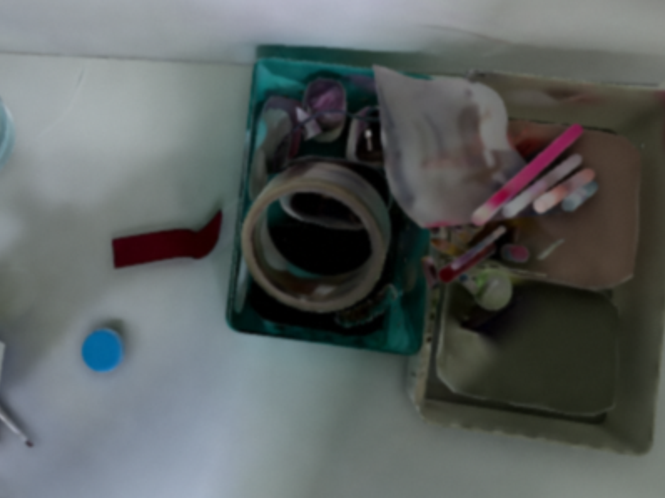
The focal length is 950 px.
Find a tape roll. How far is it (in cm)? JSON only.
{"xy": [335, 296], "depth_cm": 63.1}
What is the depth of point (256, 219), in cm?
62.7
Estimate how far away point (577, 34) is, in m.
0.615
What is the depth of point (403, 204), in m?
0.535
